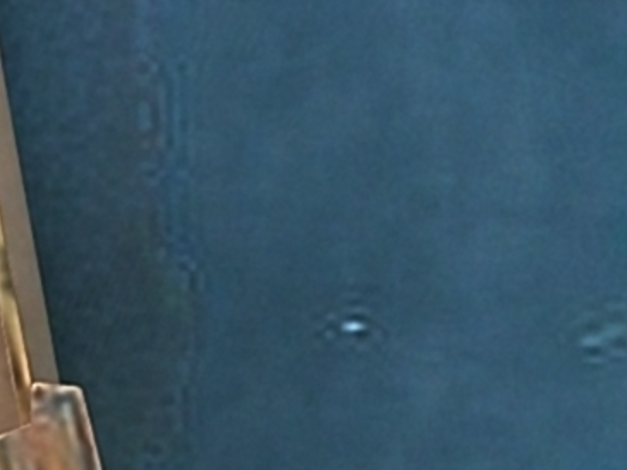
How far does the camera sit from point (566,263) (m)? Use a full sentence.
The distance between the lens and point (566,263) is 0.362 m.

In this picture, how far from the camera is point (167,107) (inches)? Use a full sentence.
Seen from the camera, point (167,107) lies at a depth of 13.5 in.

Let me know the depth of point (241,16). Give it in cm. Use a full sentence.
Looking through the camera, point (241,16) is about 34.6 cm away.

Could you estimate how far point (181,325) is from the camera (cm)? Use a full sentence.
The distance between the lens and point (181,325) is 34.6 cm.

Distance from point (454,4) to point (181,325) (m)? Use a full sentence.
The Euclidean distance from point (181,325) to point (454,4) measures 0.136 m.

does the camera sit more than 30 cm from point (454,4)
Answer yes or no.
Yes

